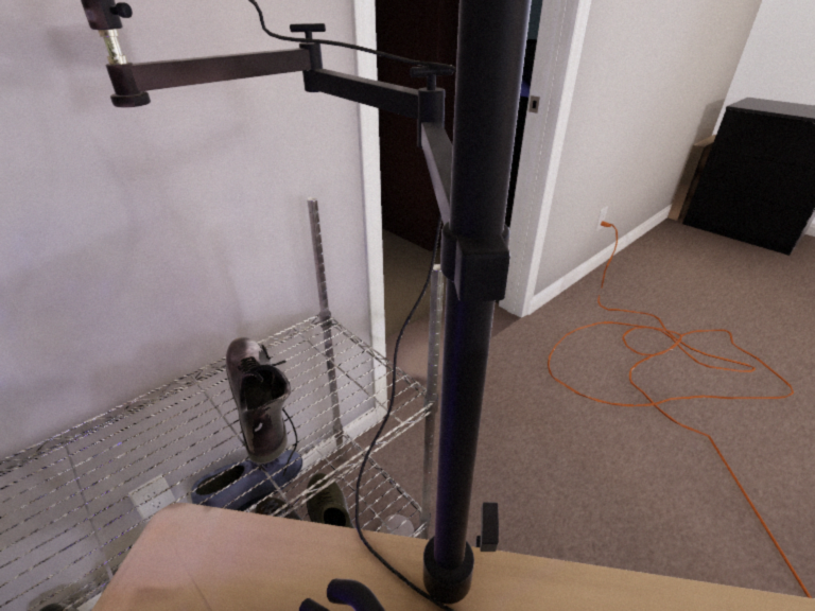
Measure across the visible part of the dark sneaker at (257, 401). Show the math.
Actual span ≈ 9.8 cm
Opposite edges: (236, 405), (288, 396)
Span in the image = sqrt((288 - 236)^2 + (405 - 396)^2) = 53 px
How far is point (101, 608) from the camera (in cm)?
43.4
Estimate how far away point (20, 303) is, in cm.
73.4
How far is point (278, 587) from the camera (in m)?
0.448
